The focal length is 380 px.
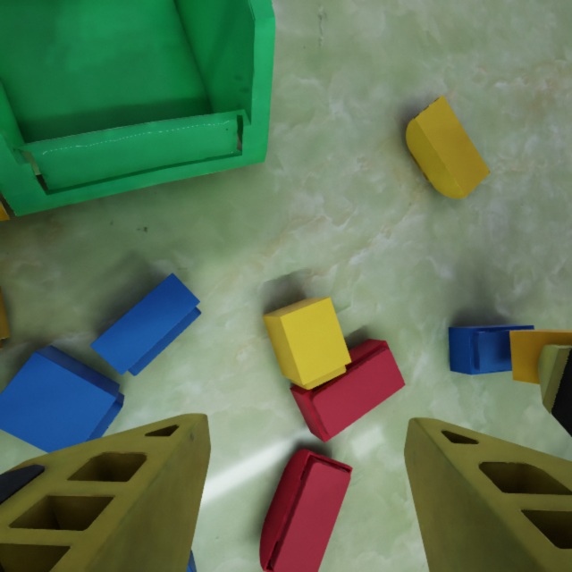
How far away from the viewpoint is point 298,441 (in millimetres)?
231

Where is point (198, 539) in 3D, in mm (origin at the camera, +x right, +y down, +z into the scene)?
(-48, 138, 207)

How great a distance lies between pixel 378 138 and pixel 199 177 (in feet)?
0.428

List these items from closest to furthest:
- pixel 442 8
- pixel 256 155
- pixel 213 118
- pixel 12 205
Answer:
pixel 12 205
pixel 213 118
pixel 256 155
pixel 442 8

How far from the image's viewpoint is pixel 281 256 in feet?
0.769

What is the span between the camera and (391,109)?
0.272 m

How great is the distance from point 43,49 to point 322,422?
0.796ft

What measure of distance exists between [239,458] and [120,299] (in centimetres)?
11.1

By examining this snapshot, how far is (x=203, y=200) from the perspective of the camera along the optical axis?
0.719 ft

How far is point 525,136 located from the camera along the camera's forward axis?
12.63 inches

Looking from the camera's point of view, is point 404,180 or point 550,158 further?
point 550,158

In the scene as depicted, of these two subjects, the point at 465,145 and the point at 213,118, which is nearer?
the point at 213,118

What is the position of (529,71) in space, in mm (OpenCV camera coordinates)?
(210, -186, 328)

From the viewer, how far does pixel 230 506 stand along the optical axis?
21.4 centimetres

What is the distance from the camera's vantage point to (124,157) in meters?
0.169

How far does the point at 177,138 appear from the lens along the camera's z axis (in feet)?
0.573

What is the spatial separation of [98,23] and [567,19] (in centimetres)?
40.3
